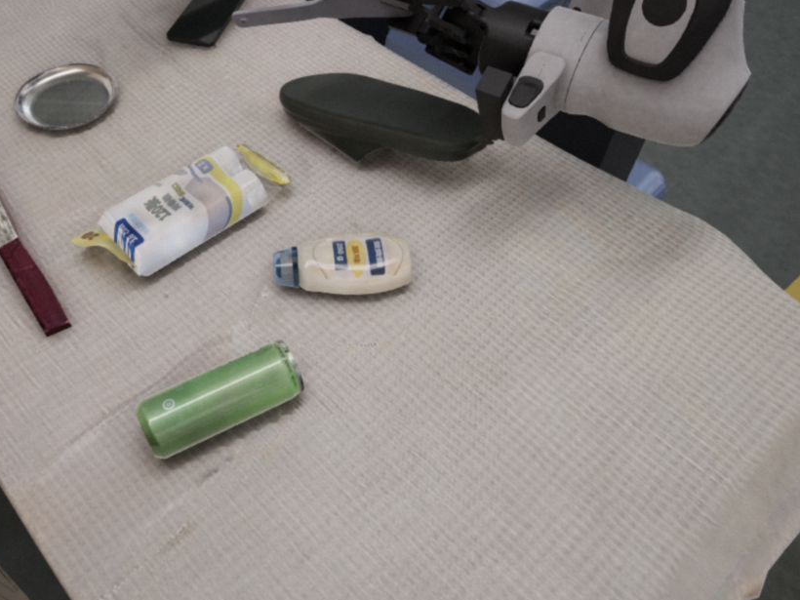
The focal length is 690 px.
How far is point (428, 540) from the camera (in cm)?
58.7
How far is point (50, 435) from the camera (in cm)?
65.3
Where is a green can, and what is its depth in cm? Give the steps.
Position in the image: (255, 377)
Edge pixels: (144, 433), (296, 364)
Apparent span = sqrt((296 - 144)**2 + (433 - 364)**2) = 167 px
Physical span ~ 14.6 cm
Depth = focal length * physical span / apparent span = 690 * 14.6 / 167 = 60.3 cm
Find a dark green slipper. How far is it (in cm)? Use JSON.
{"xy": [435, 123], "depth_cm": 78.5}
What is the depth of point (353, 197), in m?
0.82
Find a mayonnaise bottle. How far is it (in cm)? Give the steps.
Position in the image: (358, 260)
Edge pixels: (298, 263), (411, 263)
Apparent span = 411 - 298 = 113 px
Physical span ~ 11.7 cm
Depth = focal length * physical span / apparent span = 690 * 11.7 / 113 = 71.4 cm
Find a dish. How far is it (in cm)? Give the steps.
Position in the image: (73, 90)
Edge pixels: (14, 109), (117, 84)
Apparent span = sqrt((117 - 14)**2 + (109 - 84)**2) = 106 px
Physical span ~ 13.8 cm
Depth = focal length * physical span / apparent span = 690 * 13.8 / 106 = 89.8 cm
